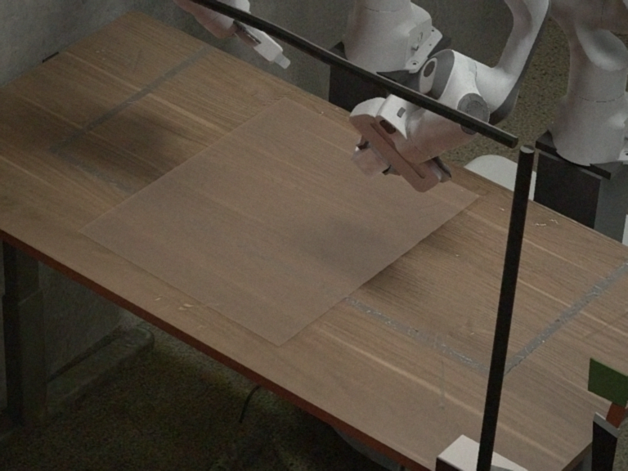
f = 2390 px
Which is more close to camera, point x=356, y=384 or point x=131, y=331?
Point x=356, y=384 is nearer.
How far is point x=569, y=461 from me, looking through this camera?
The camera is 3.97 m from point x=569, y=461.
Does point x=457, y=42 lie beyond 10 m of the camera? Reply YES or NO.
NO.
